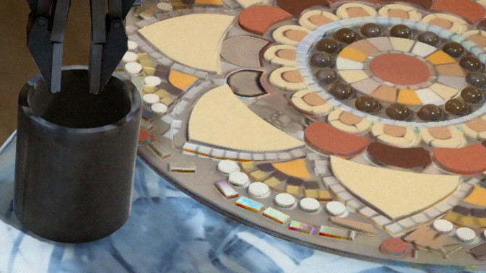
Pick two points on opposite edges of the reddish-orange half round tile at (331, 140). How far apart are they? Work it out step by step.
Real span ≈ 4.6 cm
Edges: (304, 131), (361, 151)
Span in pixels = √((361 - 304)² + (151 - 131)²) = 60 px
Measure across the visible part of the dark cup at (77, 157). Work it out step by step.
Real span ≈ 12.1 cm
Edges: (73, 243), (82, 65)
Span in pixels = √((82 - 73)² + (243 - 65)²) = 178 px
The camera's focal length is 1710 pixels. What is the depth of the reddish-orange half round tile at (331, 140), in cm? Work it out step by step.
Distance = focal length · real span / span in pixels = 1710 · 4.6 / 60 = 131.1 cm
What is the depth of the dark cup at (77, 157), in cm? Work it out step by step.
Distance = focal length · real span / span in pixels = 1710 · 12.1 / 178 = 116.2 cm
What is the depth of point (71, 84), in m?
1.17
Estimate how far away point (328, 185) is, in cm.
122.5
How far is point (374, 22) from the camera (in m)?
1.43
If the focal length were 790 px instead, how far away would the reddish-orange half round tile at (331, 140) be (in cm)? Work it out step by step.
Distance = focal length · real span / span in pixels = 790 · 4.6 / 60 = 60.6 cm
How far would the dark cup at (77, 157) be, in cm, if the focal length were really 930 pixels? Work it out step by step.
Distance = focal length · real span / span in pixels = 930 · 12.1 / 178 = 63.2 cm
